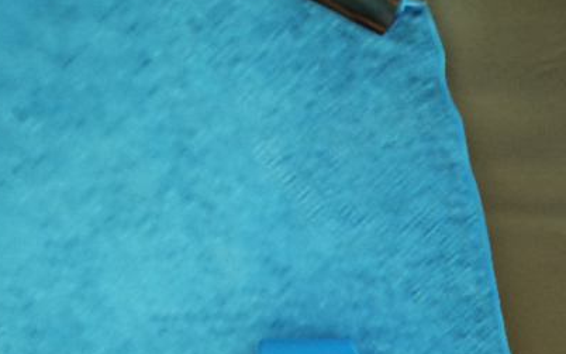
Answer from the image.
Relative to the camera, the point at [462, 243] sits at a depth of 7 inches.
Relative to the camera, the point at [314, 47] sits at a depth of 7 inches.
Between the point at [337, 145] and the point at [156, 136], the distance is 2 inches.
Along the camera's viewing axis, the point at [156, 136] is 7 inches out.
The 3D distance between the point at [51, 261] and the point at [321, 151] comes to 4 inches.
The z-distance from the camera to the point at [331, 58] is 7 inches.
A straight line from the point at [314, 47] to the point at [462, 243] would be 3 inches long.
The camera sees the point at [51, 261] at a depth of 7 inches.
